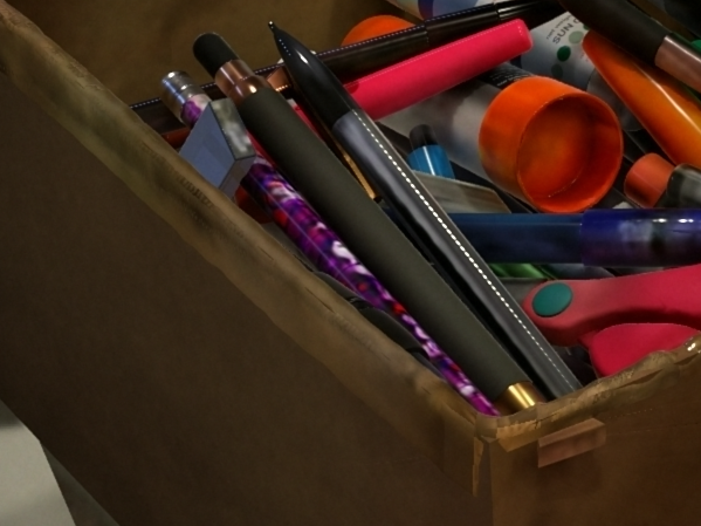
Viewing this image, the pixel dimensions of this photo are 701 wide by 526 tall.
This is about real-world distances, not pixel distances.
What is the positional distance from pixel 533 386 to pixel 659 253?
0.046 meters

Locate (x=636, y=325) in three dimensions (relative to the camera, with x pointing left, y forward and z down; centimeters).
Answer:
(-5.8, 61.8, 1.3)

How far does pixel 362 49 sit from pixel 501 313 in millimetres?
89

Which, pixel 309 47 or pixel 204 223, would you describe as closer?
pixel 204 223

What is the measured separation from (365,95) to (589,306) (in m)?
0.085

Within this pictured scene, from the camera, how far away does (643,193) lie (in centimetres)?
66.2

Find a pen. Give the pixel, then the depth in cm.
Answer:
(659,49), 66.1 cm

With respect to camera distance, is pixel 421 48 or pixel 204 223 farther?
pixel 421 48

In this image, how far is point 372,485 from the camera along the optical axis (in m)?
0.550

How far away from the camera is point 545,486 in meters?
0.521

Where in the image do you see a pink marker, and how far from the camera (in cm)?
[385,91], 68.0 cm

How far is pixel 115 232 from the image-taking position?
60.6 centimetres

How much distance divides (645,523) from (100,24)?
0.235 m

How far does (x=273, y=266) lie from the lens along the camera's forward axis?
1.813 feet

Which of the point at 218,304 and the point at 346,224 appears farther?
the point at 346,224

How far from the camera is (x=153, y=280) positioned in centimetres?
59.9

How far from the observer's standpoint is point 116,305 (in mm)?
618

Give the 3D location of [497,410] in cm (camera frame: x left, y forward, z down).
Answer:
(-2.9, 59.5, 2.9)

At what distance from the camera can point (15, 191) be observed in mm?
641
